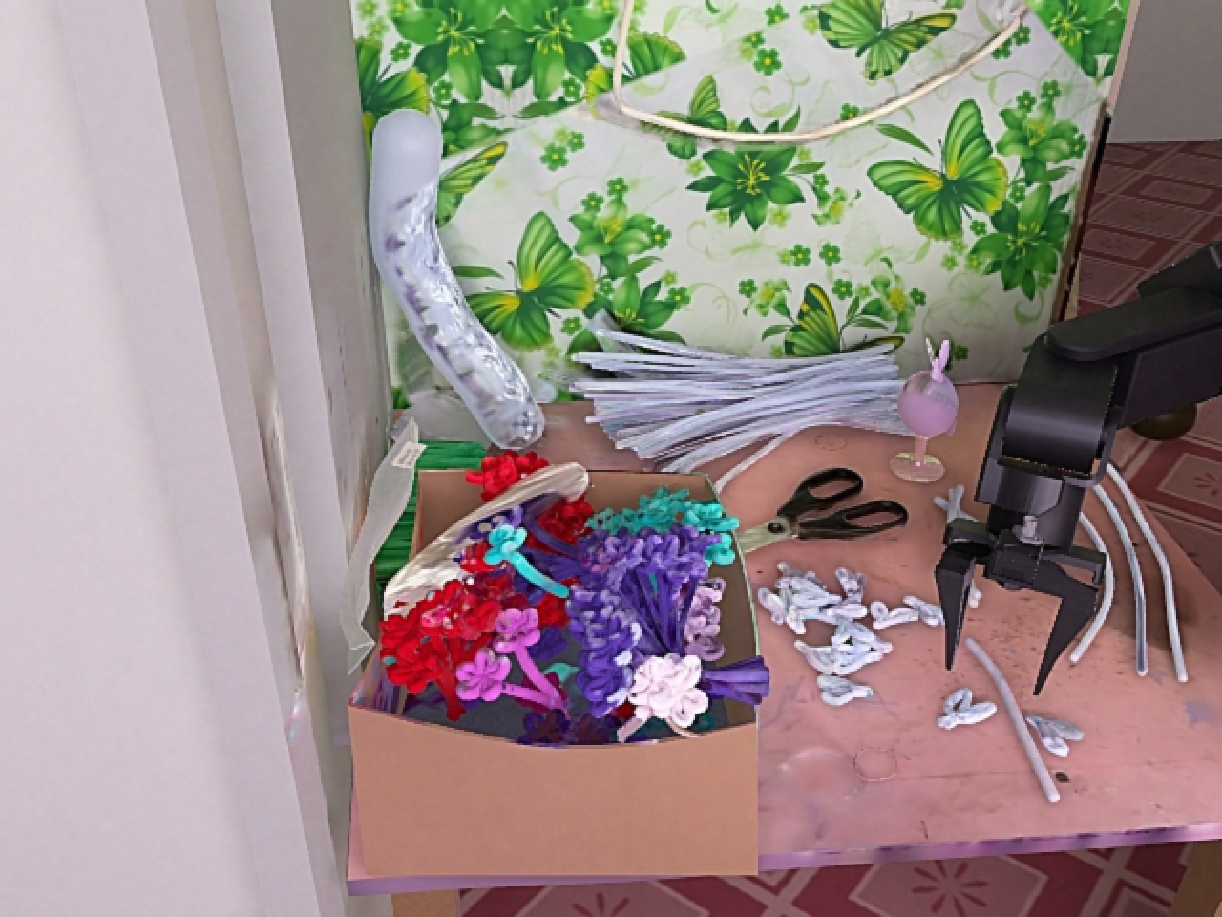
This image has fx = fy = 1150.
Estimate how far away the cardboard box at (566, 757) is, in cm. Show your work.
Actual size ≈ 22.3 cm
Edge pixels: (353, 757), (758, 757)
Size in the image = 758 − 353 = 405 px
Depth = focal length × actual size / size in the image = 1150 × 22.3 / 405 = 63.3 cm
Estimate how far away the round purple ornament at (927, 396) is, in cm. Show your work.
Actual size ≈ 8.8 cm
Edge pixels: (927, 340), (927, 437)
Size in the image = 437 − 340 = 97 px
Depth = focal length × actual size / size in the image = 1150 × 8.8 / 97 = 104.3 cm
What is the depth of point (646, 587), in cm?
68.8
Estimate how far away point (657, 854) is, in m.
0.678
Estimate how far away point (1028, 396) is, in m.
0.753
